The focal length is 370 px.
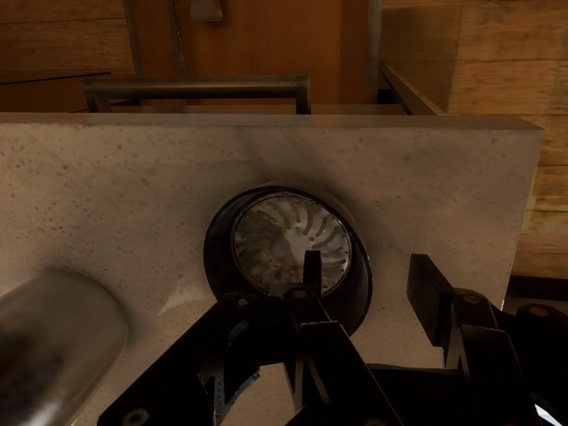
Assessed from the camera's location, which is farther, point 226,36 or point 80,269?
point 226,36

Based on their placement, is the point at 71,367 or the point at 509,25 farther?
the point at 509,25

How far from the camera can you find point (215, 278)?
0.685 feet

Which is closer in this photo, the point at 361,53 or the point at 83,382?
the point at 83,382

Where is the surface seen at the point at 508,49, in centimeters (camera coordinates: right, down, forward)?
(56.7, -41.3, 92.0)

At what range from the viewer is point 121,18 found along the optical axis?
108.0 centimetres

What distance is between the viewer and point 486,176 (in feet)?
0.58

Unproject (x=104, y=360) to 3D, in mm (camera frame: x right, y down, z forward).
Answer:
(-110, 90, 236)

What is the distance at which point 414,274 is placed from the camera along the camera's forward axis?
0.16 m

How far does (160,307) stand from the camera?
254 mm

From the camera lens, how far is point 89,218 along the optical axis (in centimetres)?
23.5

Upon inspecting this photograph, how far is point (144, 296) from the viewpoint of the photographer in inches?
9.95

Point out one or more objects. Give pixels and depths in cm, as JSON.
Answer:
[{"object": "small black bowl", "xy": [225, 266], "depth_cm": 21.4}]

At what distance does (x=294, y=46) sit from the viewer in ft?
1.50

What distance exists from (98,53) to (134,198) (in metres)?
1.13

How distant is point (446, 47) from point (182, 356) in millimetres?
1066

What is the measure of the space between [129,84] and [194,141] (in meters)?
0.11

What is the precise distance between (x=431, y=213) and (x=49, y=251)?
241 mm
